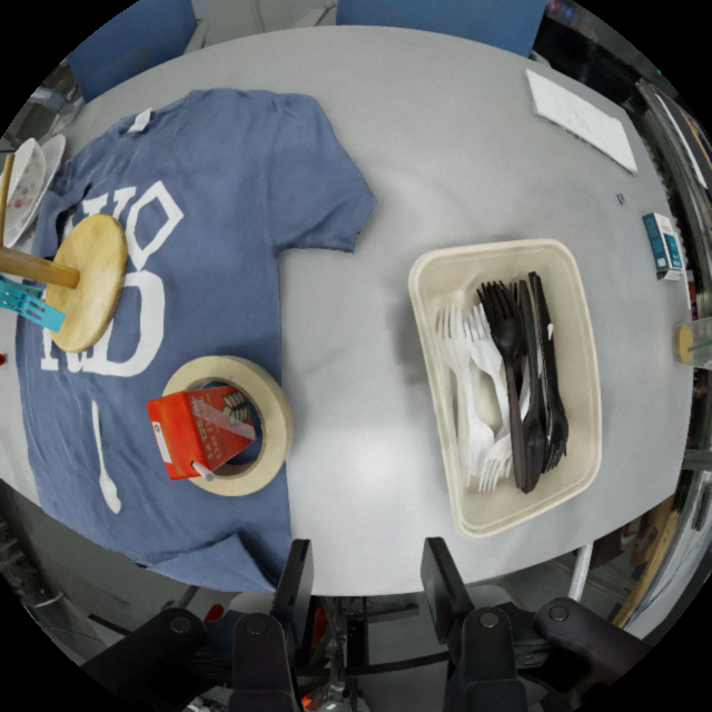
From the lens, the wooden mug tree at (91, 273) is about twenty centimetres away.
Weighing the red drink carton at (208, 433) against the beige masking tape roll at (248, 474) for camera distance, the nearer is the red drink carton.
The white napkin at (555, 105) and the beige masking tape roll at (248, 474) sit about fifty-eight centimetres from each other.
From the lens, the spot at (458, 445) is about twenty-two centimetres away.
The camera sees the blue clip at (52, 323) at a depth of seventeen centimetres.
